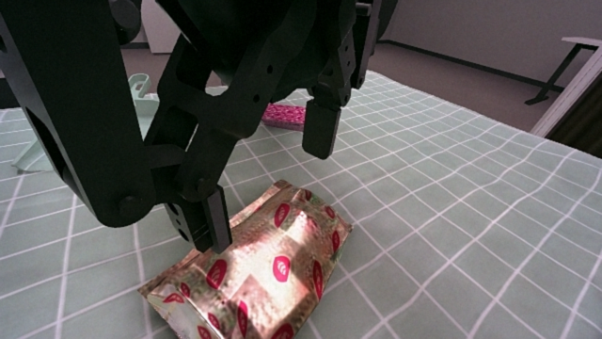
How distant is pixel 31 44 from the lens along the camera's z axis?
3.1 cm

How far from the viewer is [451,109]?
501mm

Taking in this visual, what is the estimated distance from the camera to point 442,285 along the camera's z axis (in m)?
0.192

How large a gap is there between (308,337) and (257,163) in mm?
200

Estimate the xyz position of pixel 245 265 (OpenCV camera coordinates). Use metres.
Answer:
(-0.038, 0.066, 0.155)

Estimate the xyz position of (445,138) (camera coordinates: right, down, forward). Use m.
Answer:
(0.257, -0.054, 0.400)

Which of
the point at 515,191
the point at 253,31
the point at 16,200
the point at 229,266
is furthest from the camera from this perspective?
the point at 515,191

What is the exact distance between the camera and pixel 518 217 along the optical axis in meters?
0.263

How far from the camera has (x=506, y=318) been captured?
0.175m

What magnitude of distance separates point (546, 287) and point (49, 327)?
0.384 metres

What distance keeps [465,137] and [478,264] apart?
0.931ft

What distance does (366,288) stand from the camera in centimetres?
18.4

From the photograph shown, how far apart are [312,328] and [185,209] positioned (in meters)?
0.139

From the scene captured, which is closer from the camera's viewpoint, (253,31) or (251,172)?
(253,31)

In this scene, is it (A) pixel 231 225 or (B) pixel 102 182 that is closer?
(B) pixel 102 182

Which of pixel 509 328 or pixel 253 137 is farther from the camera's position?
pixel 253 137

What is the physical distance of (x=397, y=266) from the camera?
20.2 centimetres

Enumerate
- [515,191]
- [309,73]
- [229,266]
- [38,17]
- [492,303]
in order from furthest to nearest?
[515,191], [492,303], [229,266], [309,73], [38,17]

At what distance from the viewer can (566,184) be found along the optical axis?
1.063ft

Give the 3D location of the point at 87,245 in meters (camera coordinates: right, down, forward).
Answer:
(-0.182, 0.064, 0.191)

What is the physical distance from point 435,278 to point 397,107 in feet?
1.268

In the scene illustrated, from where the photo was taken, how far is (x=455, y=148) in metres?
0.377

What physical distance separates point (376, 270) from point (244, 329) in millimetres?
120
